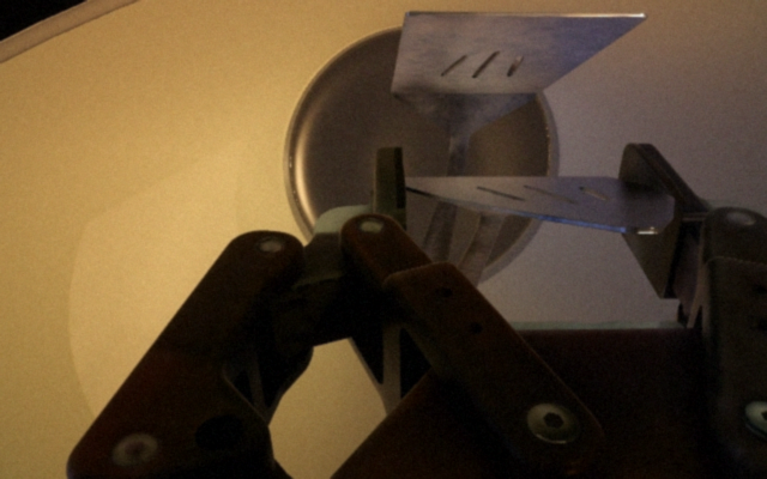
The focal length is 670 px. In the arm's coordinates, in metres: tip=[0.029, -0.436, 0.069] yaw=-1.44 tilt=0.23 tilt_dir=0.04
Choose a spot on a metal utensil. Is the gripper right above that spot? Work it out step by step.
Metal utensil: pixel (567, 49)
Spot straight below the gripper: (463, 118)
Offset right in the picture ~ 0.017 m
Offset up in the picture ~ 0.029 m
Picture right, in the arm's axes = (cos(yaw), sin(yaw)) = (cos(-1.44), sin(-1.44)) = (0.130, -0.991)
Picture up, in the arm's axes = (-sin(yaw), cos(yaw)) = (0.991, 0.130)
Move = offset right * picture right + offset up * picture up = 0.017 * (0.130, -0.991) + 0.029 * (0.991, 0.130) = (0.031, -0.013) m
Target = tip + move = (0.029, -0.436) + (0.031, -0.013) = (0.060, -0.449) m
Distance to move = sqrt(0.031**2 + (-0.013)**2) = 0.034 m
Lined up (within 0.02 m)? 0.034 >= 0.02, so no
